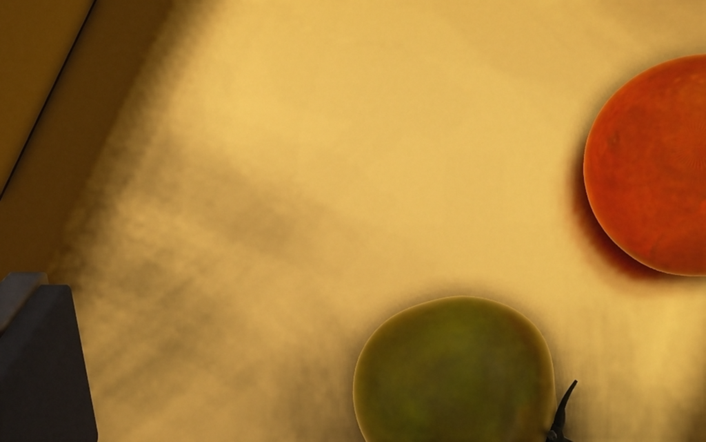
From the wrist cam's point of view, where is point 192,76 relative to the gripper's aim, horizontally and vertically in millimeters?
left: 47 millimeters, up: 8 millimeters
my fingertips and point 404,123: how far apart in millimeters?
90 millimeters
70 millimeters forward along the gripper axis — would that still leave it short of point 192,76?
yes
